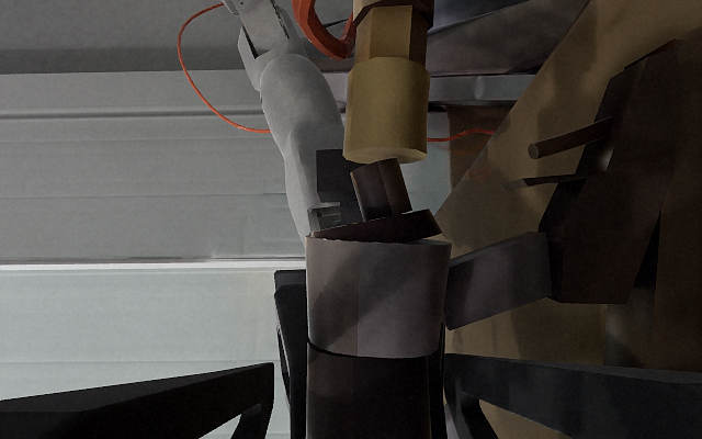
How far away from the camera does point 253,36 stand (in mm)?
472

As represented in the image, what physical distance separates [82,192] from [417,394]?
4.019 ft

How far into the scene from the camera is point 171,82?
3.445 ft

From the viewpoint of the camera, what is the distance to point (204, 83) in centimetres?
104.6

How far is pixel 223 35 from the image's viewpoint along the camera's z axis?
1566 mm

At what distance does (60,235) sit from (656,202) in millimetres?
1265

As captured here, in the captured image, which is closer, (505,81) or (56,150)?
(505,81)

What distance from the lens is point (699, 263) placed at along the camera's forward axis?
0.080m

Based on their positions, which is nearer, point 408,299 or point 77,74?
point 408,299

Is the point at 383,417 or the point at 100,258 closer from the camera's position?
the point at 383,417

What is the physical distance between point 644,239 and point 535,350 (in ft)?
0.440

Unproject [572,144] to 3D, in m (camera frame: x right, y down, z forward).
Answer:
(0.063, -0.021, 0.083)

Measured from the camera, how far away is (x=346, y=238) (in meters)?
0.081

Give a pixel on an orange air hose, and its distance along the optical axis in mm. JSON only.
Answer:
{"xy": [318, 32], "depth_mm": 139}

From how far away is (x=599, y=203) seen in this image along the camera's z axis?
0.082m

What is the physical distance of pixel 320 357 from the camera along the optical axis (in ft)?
0.276

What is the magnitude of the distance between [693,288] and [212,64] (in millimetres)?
1825

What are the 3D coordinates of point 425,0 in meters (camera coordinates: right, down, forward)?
(0.021, -0.062, 0.083)
